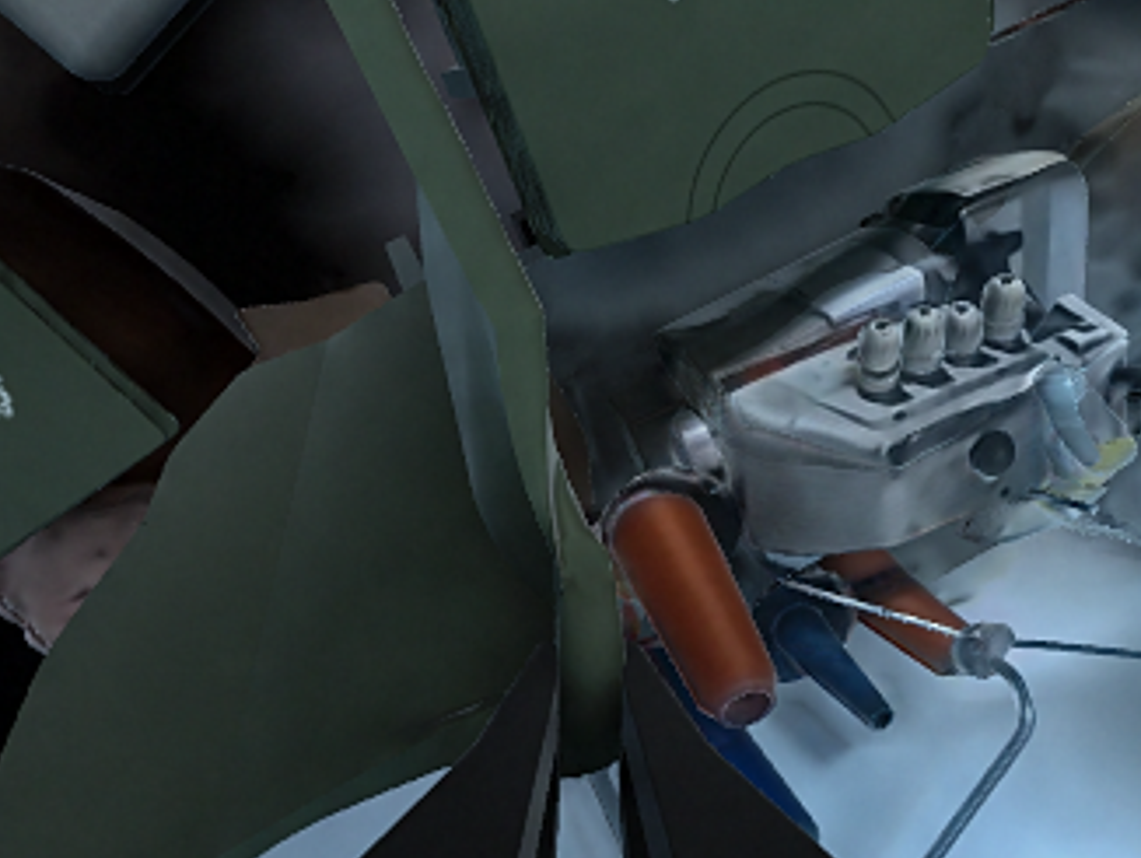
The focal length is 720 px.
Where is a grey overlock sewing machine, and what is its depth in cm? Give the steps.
Location: (852, 432)
Edge pixels: (696, 478), (1095, 311)
Span in pixels = √((1095 − 696)² + (478 − 311)²) = 433 px
Physical span ≈ 28.6 cm
Depth = focal length × physical span ÷ span in pixels = 720 × 28.6 ÷ 433 = 47.6 cm
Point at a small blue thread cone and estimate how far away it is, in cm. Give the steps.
Location: (845, 677)
Edge pixels: (782, 613), (892, 722)
Span in pixels = √((892 − 782)² + (722 − 613)²) = 155 px
Physical span ≈ 13.5 cm
Depth = focal length × physical span ÷ span in pixels = 720 × 13.5 ÷ 155 = 62.7 cm
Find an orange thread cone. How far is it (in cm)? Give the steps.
Location: (659, 527)
Edge pixels: (640, 497), (754, 724)
Span in pixels = √((754 − 640)² + (724 − 497)²) = 254 px
Physical span ≈ 17.6 cm
Depth = focal length × physical span ÷ span in pixels = 720 × 17.6 ÷ 254 = 49.9 cm
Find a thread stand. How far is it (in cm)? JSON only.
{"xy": [974, 642], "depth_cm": 44.7}
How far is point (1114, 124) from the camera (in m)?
0.633
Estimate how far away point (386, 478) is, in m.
0.200
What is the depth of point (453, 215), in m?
0.082
